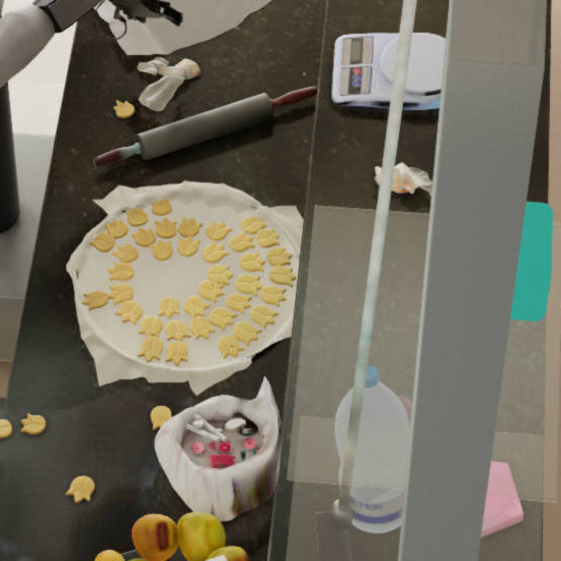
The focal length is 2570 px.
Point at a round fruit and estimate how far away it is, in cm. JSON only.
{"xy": [164, 536], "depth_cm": 404.0}
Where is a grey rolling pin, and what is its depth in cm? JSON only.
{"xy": [190, 134], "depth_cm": 465.8}
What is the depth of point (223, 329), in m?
4.415
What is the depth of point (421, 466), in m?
3.246
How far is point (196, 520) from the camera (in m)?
4.044
